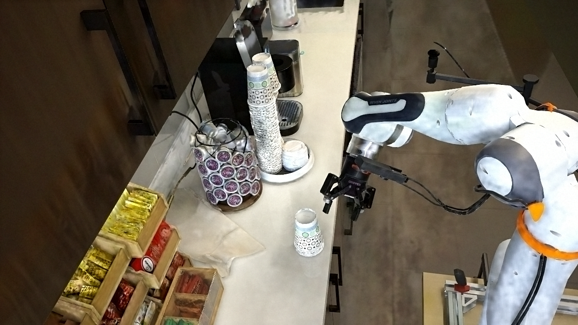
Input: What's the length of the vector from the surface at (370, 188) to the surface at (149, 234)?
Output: About 57.9 cm.
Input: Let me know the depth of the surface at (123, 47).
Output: About 72.5 cm.
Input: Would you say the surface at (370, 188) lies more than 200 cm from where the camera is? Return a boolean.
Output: False
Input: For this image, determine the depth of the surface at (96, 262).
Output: About 101.3 cm.
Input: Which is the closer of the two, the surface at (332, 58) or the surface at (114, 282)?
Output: The surface at (114, 282).
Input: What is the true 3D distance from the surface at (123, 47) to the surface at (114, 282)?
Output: About 54.7 cm.
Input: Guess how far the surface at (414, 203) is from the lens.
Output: About 259.3 cm.
